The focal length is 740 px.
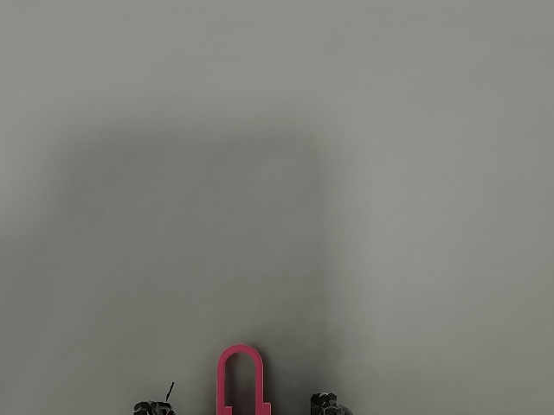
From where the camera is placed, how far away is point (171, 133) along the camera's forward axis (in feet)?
0.359

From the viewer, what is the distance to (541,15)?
0.112m

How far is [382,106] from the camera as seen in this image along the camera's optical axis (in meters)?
0.110

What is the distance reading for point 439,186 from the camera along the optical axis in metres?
0.110

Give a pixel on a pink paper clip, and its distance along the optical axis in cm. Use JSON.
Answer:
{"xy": [260, 406], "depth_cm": 10.6}

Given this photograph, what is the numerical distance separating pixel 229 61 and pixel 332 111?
1.7 cm

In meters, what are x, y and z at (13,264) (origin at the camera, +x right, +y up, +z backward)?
(-0.039, -0.008, -0.108)

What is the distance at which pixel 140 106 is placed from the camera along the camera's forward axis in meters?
0.110

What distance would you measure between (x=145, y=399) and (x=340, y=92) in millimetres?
54

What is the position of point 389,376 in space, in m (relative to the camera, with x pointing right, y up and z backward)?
(0.016, -0.025, -0.109)

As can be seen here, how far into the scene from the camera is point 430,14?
0.111 m

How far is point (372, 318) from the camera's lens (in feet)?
0.357

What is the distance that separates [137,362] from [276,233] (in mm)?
28

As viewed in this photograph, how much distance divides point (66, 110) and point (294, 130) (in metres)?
0.034

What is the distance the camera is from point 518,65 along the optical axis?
0.111m
